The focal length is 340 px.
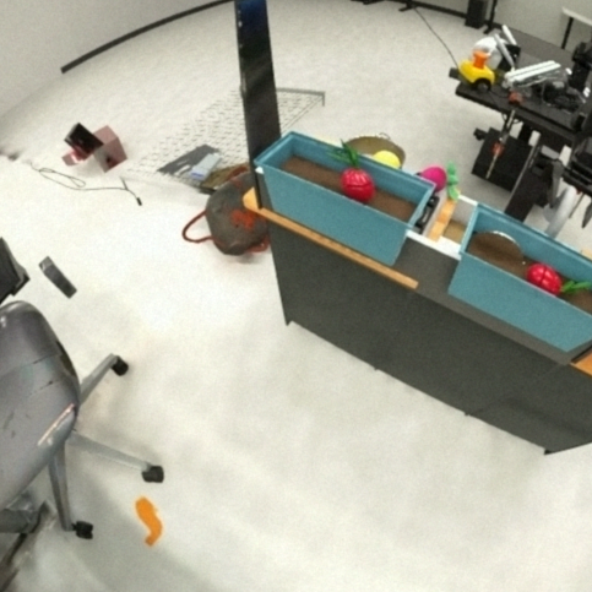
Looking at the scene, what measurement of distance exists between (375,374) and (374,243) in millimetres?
673

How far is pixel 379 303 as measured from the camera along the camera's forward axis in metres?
0.707

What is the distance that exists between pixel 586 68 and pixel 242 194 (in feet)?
4.322

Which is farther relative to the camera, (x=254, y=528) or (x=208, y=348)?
(x=208, y=348)

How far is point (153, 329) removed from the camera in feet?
3.894

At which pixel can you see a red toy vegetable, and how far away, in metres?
(538,273), 0.371 metres

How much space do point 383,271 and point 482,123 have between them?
193.0 centimetres

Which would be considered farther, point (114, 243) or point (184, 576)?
point (114, 243)

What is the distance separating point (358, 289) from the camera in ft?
2.345

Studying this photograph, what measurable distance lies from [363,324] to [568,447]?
76.4 centimetres

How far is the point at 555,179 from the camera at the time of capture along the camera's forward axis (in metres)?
0.417

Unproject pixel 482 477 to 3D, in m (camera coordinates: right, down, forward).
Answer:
(0.559, 0.590, 0.850)

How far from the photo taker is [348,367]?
3.550 ft

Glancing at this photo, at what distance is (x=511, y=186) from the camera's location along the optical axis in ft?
4.386

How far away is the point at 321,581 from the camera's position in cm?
74.3

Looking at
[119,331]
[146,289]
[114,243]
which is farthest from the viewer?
[114,243]

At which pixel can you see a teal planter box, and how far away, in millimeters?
(390,234), 456 millimeters

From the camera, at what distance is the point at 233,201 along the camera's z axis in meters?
1.291

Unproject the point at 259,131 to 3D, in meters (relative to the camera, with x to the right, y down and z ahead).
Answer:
(-0.066, -0.278, 0.529)
